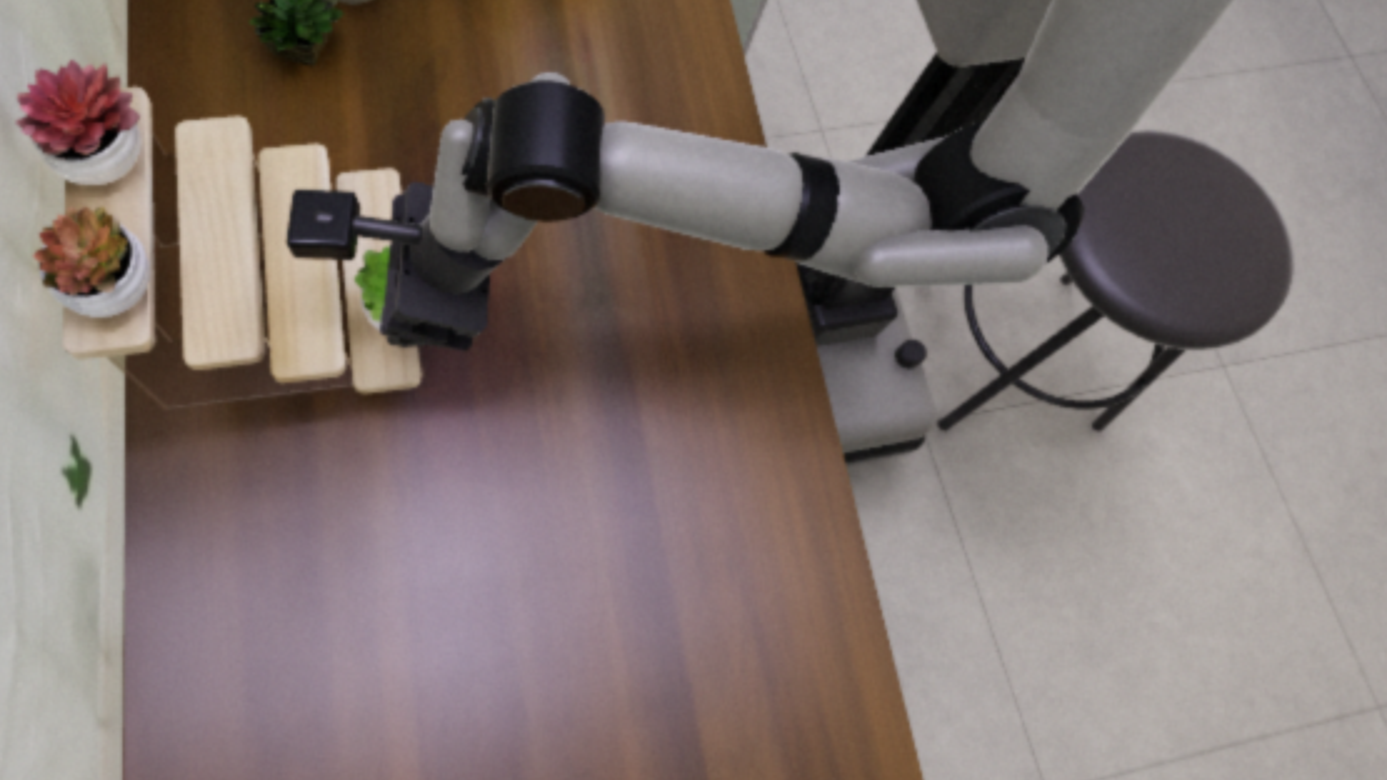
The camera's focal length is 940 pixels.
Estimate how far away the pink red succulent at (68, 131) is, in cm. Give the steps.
Actual span ≈ 6.6 cm
Endpoints: (40, 155), (119, 89)
Apparent span = √((119 − 40)² + (155 − 89)²) = 103 px
Depth = focal length × actual span ÷ apparent span = 940 × 6.6 ÷ 103 = 60.2 cm
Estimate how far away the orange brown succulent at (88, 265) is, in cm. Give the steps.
Actual span ≈ 5.9 cm
Endpoints: (54, 297), (128, 230)
Apparent span = √((128 − 54)² + (297 − 230)²) = 100 px
Depth = focal length × actual span ÷ apparent span = 940 × 5.9 ÷ 100 = 55.5 cm
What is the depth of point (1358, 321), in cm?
177.5
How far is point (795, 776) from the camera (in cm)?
72.8
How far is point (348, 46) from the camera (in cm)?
91.9
